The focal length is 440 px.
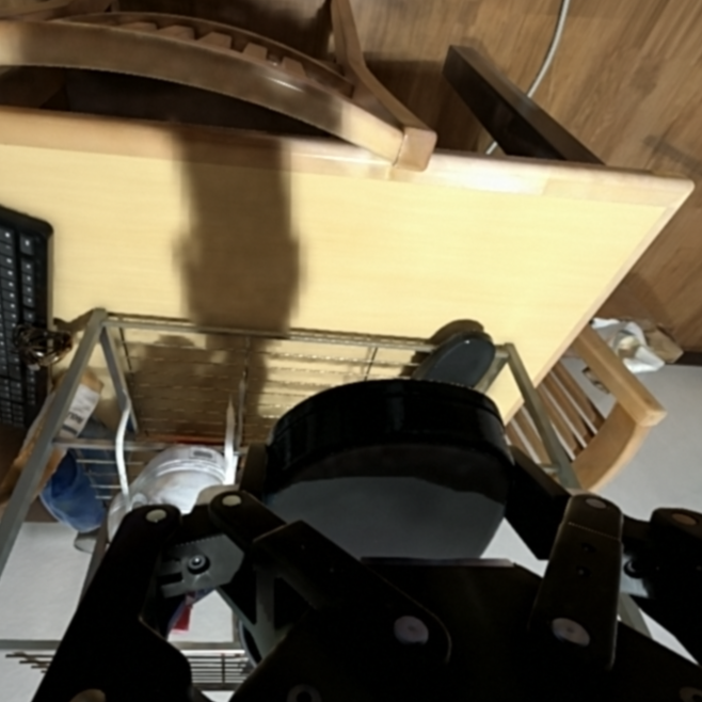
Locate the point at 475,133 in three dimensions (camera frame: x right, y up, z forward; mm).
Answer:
(310, 556, 1257)

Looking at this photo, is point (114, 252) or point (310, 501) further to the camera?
point (114, 252)

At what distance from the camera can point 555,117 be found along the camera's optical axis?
1.26 m

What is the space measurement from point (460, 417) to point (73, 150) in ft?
1.68

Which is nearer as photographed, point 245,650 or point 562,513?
point 562,513

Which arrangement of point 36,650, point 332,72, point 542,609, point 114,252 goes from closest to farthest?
point 542,609 → point 36,650 → point 114,252 → point 332,72

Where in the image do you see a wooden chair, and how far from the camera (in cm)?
(300,97), 35.0 cm

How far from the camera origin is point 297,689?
62 mm

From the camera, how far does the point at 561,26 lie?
3.627ft

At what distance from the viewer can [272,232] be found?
0.54 m

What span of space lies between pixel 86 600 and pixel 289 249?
51.8 centimetres

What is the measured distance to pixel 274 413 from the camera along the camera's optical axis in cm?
79.0

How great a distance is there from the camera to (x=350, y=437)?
112mm

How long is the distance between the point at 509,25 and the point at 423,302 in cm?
83.5

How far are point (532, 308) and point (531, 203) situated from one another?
0.17m

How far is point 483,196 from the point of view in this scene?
0.54 meters

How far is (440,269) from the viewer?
23.91 inches

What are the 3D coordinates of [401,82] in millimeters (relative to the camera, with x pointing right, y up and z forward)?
(108, 636, 1147)
